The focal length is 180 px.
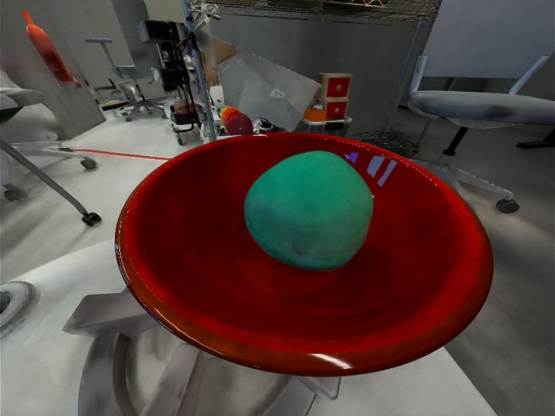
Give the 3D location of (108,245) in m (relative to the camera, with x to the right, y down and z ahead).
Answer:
(-0.149, 0.033, 0.158)

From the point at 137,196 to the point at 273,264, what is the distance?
8.0 cm

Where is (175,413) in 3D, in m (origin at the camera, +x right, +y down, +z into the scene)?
(-0.038, 0.076, 0.066)

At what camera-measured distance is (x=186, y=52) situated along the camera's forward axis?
123.2 centimetres

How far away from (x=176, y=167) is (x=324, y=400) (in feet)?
0.485

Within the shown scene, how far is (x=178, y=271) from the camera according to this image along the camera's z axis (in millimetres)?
75

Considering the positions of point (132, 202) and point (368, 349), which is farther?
point (132, 202)

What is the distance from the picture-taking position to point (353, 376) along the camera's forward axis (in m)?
0.094

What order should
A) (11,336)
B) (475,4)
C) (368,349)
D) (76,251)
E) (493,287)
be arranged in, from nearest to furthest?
(368,349) → (11,336) → (76,251) → (493,287) → (475,4)

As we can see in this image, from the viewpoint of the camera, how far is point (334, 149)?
0.489 ft

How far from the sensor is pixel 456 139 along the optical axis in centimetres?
79.7

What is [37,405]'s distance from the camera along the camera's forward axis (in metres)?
0.085

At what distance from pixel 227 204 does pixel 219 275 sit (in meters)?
0.060

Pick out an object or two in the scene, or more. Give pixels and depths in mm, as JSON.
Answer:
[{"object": "green ball", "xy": [322, 188], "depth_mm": 73}]

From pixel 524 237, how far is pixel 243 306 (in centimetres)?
124.8

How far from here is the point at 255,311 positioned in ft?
0.260

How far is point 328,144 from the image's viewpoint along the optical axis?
0.150 meters

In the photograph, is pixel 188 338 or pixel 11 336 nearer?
pixel 188 338
